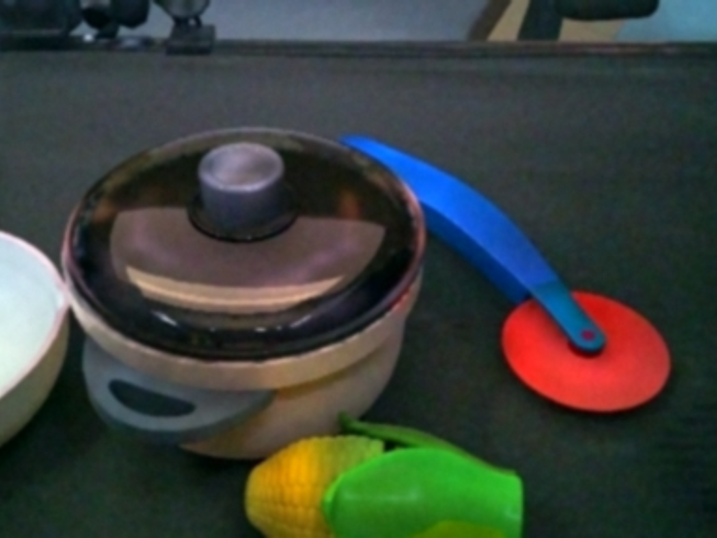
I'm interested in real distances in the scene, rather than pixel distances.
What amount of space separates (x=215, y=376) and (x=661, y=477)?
0.495 ft

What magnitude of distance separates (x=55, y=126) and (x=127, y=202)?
0.593 feet

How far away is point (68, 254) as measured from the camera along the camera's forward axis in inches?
11.19

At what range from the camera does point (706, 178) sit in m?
0.433

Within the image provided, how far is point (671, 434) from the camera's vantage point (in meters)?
0.318

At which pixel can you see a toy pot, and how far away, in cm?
(183,393), 26.1 cm

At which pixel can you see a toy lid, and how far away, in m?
(210, 200), 0.280 m

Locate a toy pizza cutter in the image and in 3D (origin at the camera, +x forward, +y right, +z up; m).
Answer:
[590,346], at (0.329, 0.082, -0.027)

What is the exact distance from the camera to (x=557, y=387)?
32.1 centimetres

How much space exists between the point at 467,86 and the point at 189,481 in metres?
0.278

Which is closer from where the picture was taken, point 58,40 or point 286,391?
point 286,391

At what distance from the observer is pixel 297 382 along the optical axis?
265 millimetres

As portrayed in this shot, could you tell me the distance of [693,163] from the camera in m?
0.442

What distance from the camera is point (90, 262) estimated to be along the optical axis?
27.6 centimetres

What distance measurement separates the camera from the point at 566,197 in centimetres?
41.9

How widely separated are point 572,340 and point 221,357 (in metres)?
0.138

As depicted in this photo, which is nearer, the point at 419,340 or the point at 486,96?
the point at 419,340

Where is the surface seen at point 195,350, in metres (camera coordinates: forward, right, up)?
(0.255, -0.046, -0.023)

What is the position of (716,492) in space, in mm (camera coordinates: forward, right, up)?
(301, 114, -72)
